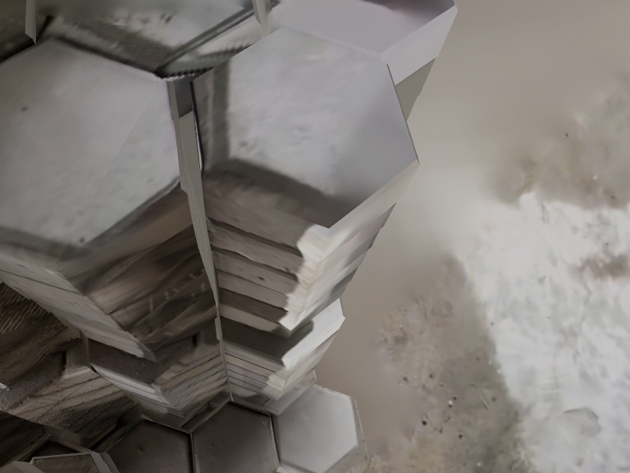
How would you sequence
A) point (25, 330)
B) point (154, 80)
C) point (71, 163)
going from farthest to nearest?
point (25, 330)
point (154, 80)
point (71, 163)

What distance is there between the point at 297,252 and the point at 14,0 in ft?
1.14

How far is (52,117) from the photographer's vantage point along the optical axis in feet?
1.51

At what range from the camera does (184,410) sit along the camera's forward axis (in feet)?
3.63

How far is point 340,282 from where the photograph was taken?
783mm

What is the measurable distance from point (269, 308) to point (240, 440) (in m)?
0.64

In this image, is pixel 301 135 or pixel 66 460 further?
pixel 66 460

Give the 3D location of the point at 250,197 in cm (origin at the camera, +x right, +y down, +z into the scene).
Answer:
(-5.4, -3.3, 45.7)

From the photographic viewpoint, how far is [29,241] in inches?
16.47

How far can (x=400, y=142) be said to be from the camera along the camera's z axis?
0.50 meters

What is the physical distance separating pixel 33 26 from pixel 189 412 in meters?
0.88

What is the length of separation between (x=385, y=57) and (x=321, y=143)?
12.1 cm

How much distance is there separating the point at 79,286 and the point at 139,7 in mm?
262

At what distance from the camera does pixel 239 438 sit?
4.168ft

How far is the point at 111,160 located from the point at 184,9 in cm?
17.0

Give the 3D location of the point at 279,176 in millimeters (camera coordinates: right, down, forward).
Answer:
(-31, -52, 468)

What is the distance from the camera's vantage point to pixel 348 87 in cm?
51.5

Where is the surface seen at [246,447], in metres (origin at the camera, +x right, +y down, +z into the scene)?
(-0.159, 0.488, 1.264)

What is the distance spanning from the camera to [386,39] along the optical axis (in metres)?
0.54

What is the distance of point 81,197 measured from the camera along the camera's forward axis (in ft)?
1.43

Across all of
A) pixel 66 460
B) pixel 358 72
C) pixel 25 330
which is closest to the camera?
pixel 358 72

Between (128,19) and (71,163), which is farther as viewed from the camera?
(128,19)

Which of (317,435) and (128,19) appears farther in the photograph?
(317,435)
